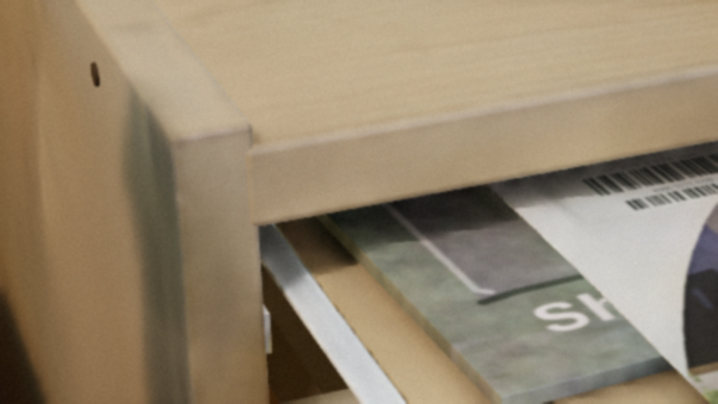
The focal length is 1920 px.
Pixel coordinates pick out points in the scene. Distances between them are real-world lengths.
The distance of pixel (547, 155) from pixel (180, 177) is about three inches.
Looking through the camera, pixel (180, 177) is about fifteen inches away.
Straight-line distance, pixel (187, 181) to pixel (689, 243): four inches.
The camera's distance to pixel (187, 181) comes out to fifteen inches.
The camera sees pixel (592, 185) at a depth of seventeen inches.
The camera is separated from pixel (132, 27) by seventeen inches.
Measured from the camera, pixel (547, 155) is sixteen inches away.
